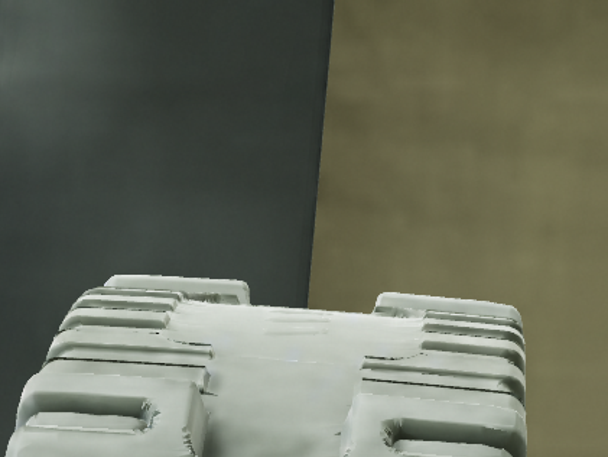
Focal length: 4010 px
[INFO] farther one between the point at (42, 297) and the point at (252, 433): the point at (42, 297)
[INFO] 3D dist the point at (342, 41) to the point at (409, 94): 2.3 cm
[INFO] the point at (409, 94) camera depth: 105.5 cm
